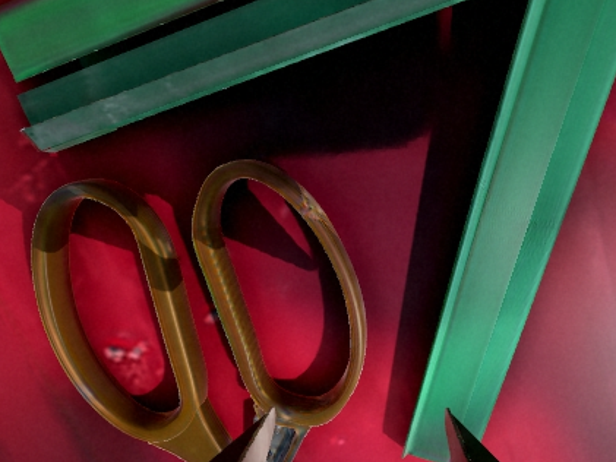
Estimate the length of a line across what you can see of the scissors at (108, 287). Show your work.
Real size ≈ 9.2 cm
Endpoints: (77, 181), (156, 447)
Apparent size = sqrt((156 - 77)^2 + (447 - 181)^2) = 277 px
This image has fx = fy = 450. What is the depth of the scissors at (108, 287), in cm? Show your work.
Distance = focal length * real size / apparent size = 450 * 9.2 / 277 = 14.9 cm
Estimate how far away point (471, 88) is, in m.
0.130
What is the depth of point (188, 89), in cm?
12.5
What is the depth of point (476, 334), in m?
0.148
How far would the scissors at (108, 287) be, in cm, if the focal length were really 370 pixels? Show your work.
Distance = focal length * real size / apparent size = 370 * 9.2 / 277 = 12.3 cm
